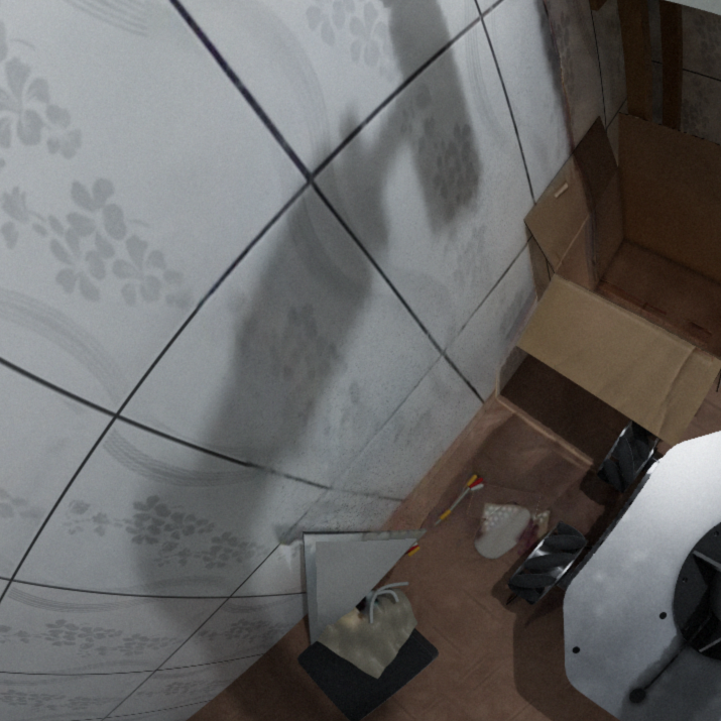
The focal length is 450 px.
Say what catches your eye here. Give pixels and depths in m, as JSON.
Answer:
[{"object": "brown cardboard box", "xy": [675, 234], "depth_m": 0.881}]

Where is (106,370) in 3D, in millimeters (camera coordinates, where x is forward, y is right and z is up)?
(388, -247, -16)

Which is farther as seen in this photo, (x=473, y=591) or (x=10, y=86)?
(x=473, y=591)

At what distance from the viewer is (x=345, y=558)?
825 mm

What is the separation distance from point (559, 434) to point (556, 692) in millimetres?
639

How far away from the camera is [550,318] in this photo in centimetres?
84.0

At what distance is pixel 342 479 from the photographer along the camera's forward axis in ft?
2.63

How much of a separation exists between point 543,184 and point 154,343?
0.69 m

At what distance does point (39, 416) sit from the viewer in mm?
360

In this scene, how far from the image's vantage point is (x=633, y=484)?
34.16 inches

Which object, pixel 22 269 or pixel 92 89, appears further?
pixel 22 269

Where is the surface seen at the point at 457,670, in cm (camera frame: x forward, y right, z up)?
(89.0, 22.2, -75.9)

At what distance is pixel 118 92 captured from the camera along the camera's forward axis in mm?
261

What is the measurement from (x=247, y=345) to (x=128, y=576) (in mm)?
423

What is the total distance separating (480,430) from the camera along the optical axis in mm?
1096

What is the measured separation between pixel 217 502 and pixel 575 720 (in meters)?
0.94

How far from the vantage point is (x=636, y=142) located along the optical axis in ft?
2.42
